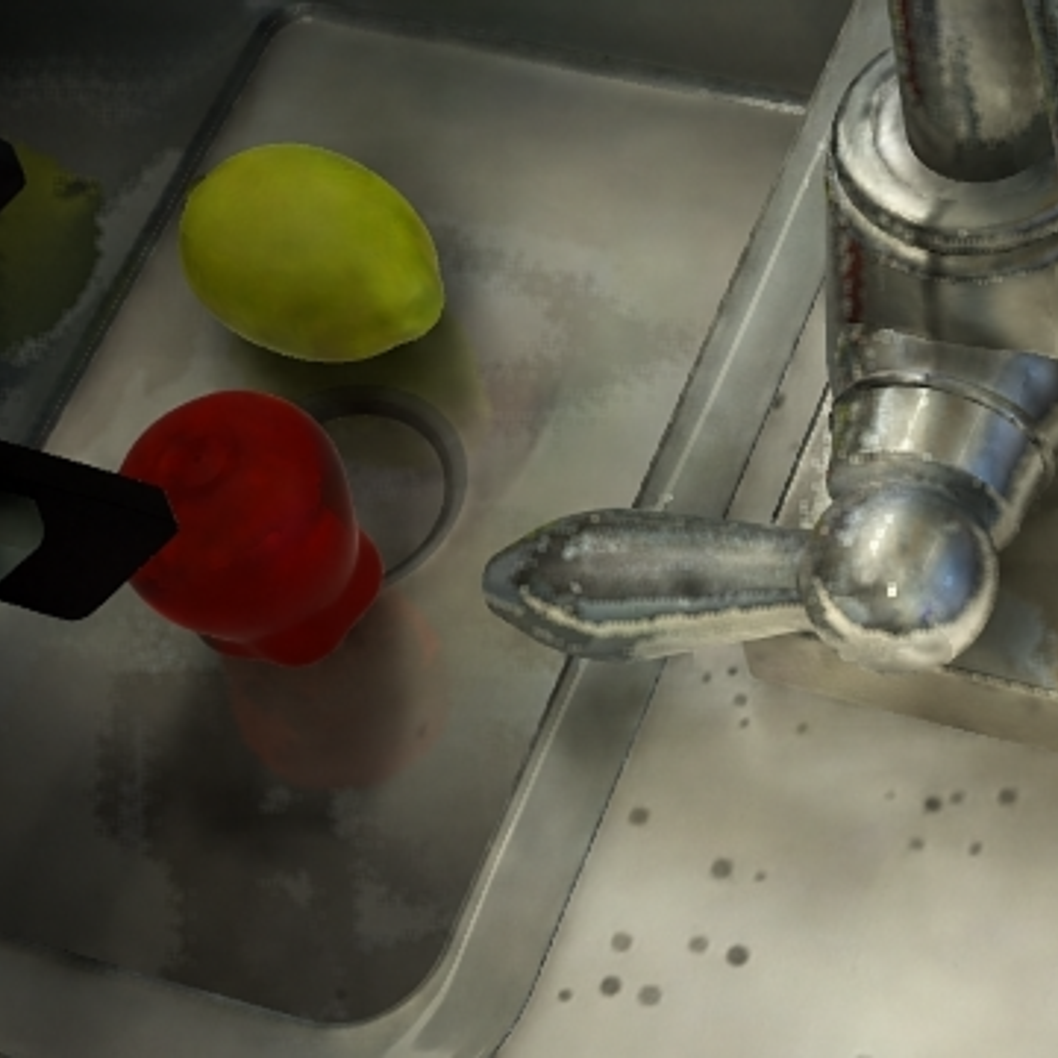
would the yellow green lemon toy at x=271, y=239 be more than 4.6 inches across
No.
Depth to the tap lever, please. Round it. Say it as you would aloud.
Thirteen inches.
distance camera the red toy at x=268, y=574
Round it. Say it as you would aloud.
Seventeen inches.
